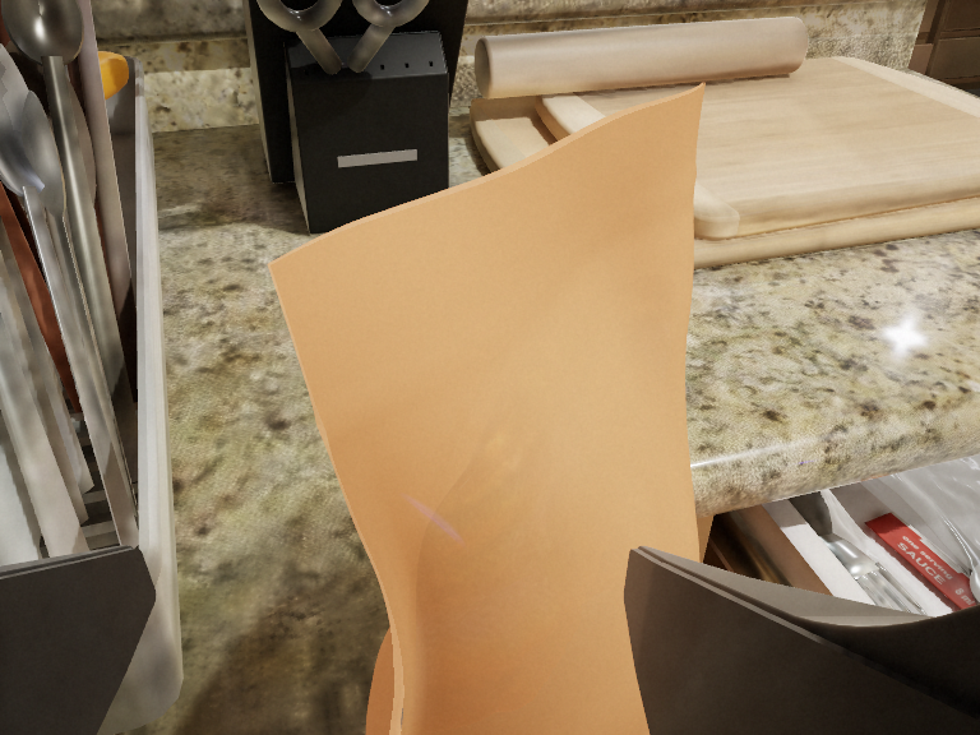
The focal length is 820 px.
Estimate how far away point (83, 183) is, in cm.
26.6
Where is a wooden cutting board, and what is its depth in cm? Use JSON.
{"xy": [928, 222], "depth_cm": 54.1}
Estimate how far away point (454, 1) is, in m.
0.489
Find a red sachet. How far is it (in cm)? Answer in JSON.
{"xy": [933, 559], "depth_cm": 47.5}
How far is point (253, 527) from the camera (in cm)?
33.0
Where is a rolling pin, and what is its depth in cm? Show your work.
Pixel: (505, 68)
Endpoints: (639, 25), (643, 86)
Size in pixels = √((643 − 639)² + (86 − 25)²) = 61 px
True size ≈ 4.8 cm
Distance = focal length × true size ÷ size in pixels = 820 × 4.8 ÷ 61 = 64.5 cm
